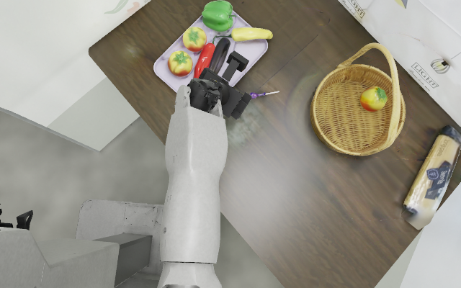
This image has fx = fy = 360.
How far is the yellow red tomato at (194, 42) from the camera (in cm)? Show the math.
Real size ≈ 6.9 cm
Opposite edges: (194, 26), (194, 51)
Apparent size = 51 - 26 = 25 px
Depth = focal length * real size / apparent size = 360 * 6.9 / 25 = 99.4 cm
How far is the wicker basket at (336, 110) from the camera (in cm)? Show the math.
Real size ≈ 25.7 cm
Opposite edges: (345, 60), (367, 155)
Apparent size = sqrt((367 - 345)^2 + (155 - 60)^2) = 98 px
Depth = focal length * real size / apparent size = 360 * 25.7 / 98 = 94.4 cm
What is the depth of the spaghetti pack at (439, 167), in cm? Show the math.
Real size ≈ 30.1 cm
Opposite edges: (411, 224), (457, 131)
Apparent size = sqrt((457 - 411)^2 + (224 - 131)^2) = 104 px
Depth = focal length * real size / apparent size = 360 * 30.1 / 104 = 104.2 cm
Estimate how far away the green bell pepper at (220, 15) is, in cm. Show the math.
Real size ≈ 9.4 cm
Opposite edges: (204, 7), (233, 22)
Apparent size = sqrt((233 - 204)^2 + (22 - 7)^2) = 33 px
Depth = focal length * real size / apparent size = 360 * 9.4 / 33 = 102.5 cm
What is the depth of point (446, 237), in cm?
103.0
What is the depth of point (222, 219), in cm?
169.6
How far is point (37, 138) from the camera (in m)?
1.765
